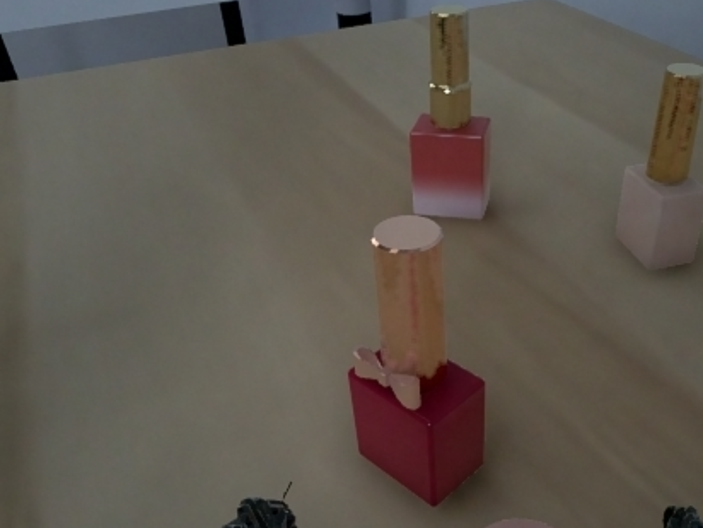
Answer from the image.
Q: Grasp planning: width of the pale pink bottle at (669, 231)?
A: 3.3 centimeters
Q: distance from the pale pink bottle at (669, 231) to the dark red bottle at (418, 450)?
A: 14.5 centimeters
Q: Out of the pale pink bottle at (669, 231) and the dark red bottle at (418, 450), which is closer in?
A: the dark red bottle
